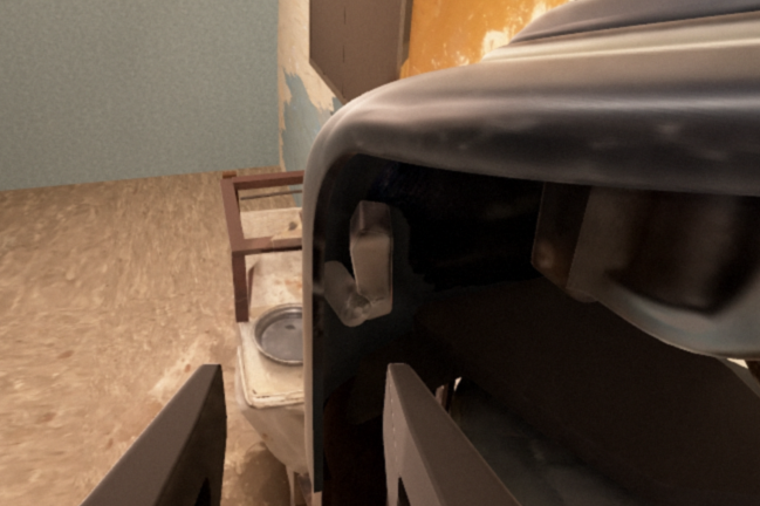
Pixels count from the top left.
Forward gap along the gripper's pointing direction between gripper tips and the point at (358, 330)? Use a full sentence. Measured along the approach axis, the fingertips are short of the point at (358, 330) by 4.1 cm.
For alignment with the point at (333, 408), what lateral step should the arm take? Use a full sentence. The left/right displacement of the point at (333, 408) relative to the tool tip is 0.6 cm to the right.
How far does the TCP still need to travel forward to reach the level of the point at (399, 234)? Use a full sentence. The fingertips would draw level with the point at (399, 234) after a forward move of 4.8 cm.
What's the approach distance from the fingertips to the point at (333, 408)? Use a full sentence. Along where the gripper points, the separation between its tips and the point at (333, 408) is 3.5 cm.
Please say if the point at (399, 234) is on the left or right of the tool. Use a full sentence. To center on the point at (399, 234), the arm must translate right.
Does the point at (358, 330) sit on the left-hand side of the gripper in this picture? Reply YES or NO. NO
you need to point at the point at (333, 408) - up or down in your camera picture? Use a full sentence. Pointing the TCP at the point at (333, 408) means moving it in the image down.
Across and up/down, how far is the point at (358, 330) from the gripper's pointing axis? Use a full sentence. Move the gripper 1.2 cm to the right and 2.5 cm down.
